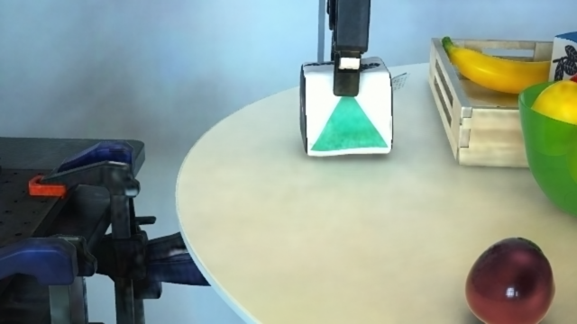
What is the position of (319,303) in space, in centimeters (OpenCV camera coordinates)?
(1.9, 8.8, 53.2)

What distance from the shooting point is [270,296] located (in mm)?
540

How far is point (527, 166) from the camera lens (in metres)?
0.769

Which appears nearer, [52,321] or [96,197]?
[52,321]

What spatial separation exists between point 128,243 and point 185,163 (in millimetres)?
141

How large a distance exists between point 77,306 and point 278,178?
0.195 m

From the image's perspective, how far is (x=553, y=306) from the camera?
53.4 cm

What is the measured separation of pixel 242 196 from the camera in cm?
69.4

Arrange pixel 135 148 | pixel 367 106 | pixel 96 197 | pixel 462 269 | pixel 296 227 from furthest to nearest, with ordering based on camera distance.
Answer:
pixel 135 148 → pixel 96 197 → pixel 367 106 → pixel 296 227 → pixel 462 269

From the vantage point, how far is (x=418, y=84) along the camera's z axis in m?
1.042

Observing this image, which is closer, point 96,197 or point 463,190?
point 463,190

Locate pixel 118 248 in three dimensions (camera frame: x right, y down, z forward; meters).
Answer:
(-0.170, 0.087, 0.862)

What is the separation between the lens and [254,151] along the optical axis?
2.620ft

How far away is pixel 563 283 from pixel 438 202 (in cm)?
14.7

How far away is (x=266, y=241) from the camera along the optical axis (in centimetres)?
61.5

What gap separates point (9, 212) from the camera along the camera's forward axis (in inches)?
31.37

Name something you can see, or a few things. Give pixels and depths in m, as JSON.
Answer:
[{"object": "dark purple plum", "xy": [508, 290], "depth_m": 0.481}]

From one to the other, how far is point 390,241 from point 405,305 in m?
0.093
